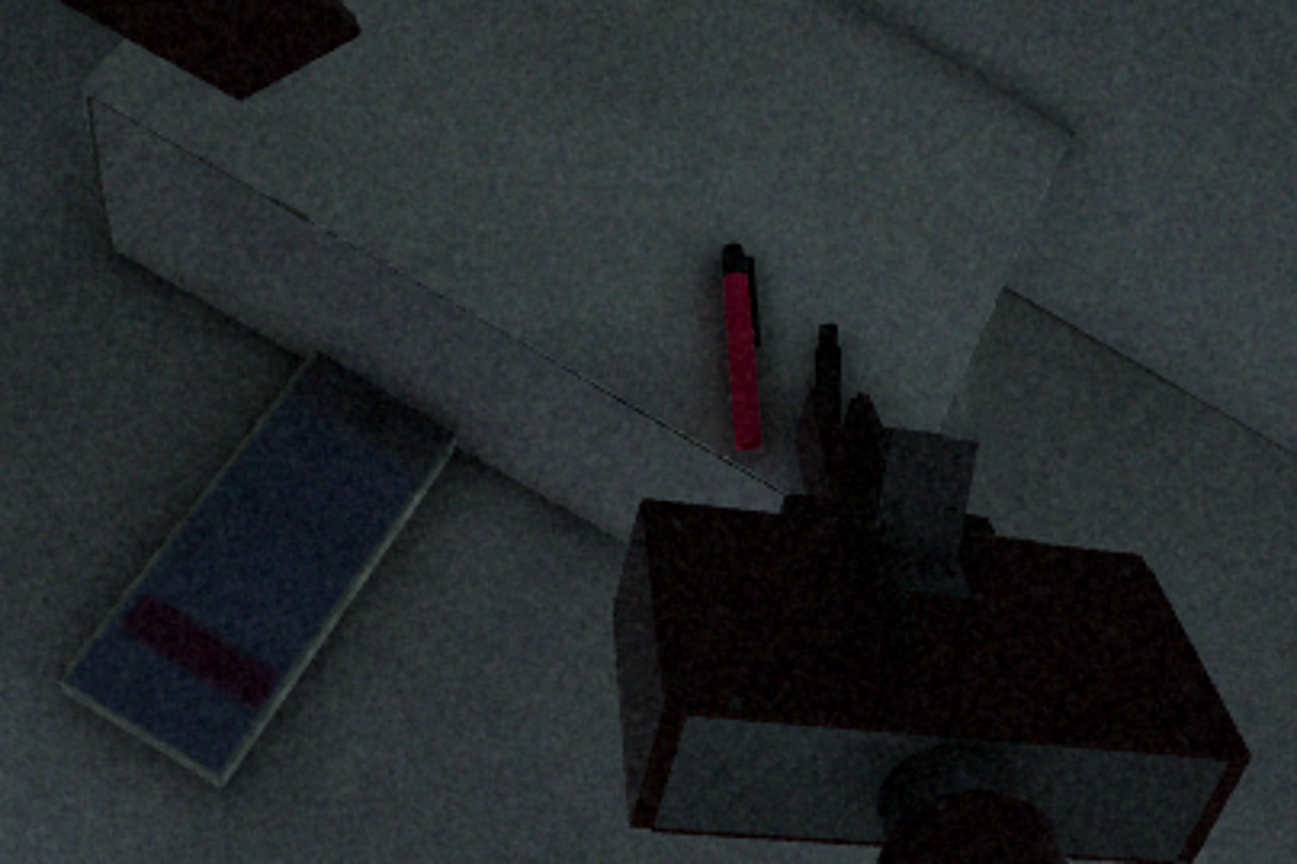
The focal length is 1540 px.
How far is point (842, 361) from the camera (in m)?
0.574
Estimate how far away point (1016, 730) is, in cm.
39.7
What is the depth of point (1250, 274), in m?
0.675
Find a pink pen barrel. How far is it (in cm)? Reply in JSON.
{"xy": [736, 277], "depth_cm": 56.7}
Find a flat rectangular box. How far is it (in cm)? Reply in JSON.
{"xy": [242, 579], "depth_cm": 58.1}
